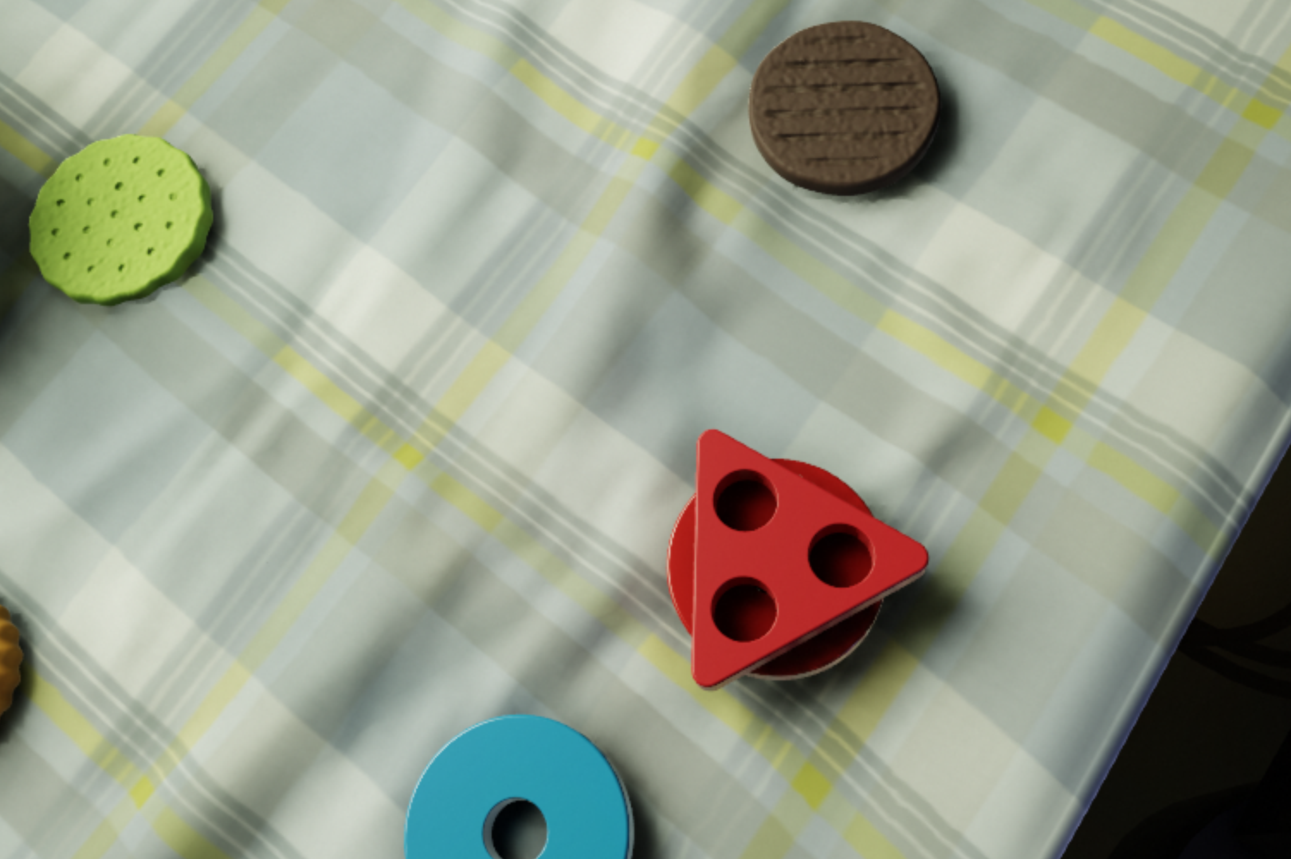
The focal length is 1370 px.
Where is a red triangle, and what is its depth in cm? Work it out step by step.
Position in the image: (777, 571)
Edge pixels: (694, 559), (926, 565)
Apparent span = √((926 − 694)² + (565 − 559)²) = 232 px
Actual span ≈ 4.5 cm
Depth = focal length × actual span / apparent span = 1370 × 4.5 / 232 = 26.6 cm
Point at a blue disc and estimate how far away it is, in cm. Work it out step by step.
Position in the image: (593, 798)
Edge pixels: (404, 835), (634, 835)
Apparent span = 634 − 404 = 230 px
Actual span ≈ 4.6 cm
Depth = focal length × actual span / apparent span = 1370 × 4.6 / 230 = 27.4 cm
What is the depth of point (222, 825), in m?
0.278
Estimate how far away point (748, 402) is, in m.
0.301
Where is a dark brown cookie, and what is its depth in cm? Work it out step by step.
Position in the image: (844, 112)
Edge pixels: (748, 108), (941, 108)
Apparent span = 941 − 748 = 193 px
Actual span ≈ 4.4 cm
Depth = focal length × actual span / apparent span = 1370 × 4.4 / 193 = 31.2 cm
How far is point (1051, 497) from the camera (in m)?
0.283
